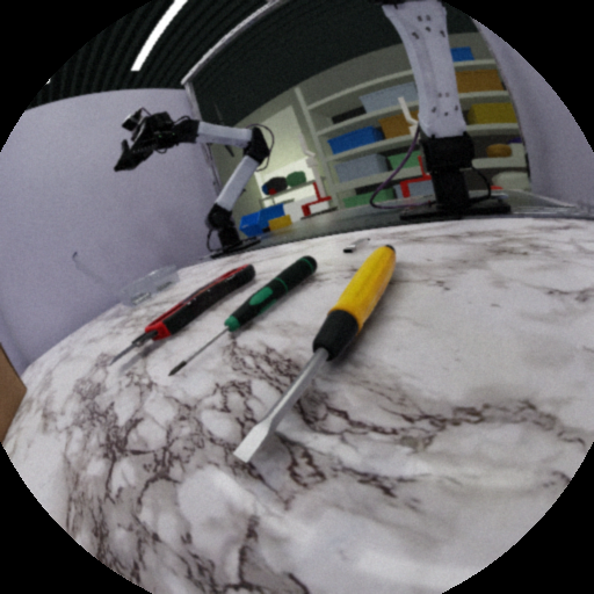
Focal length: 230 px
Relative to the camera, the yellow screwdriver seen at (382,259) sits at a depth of 134 mm.
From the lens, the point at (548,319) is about 56 mm away.
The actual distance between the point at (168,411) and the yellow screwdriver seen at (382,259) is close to 146 mm.
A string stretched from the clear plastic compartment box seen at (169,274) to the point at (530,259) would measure 561 mm.
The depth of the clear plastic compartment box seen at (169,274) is 441 mm.
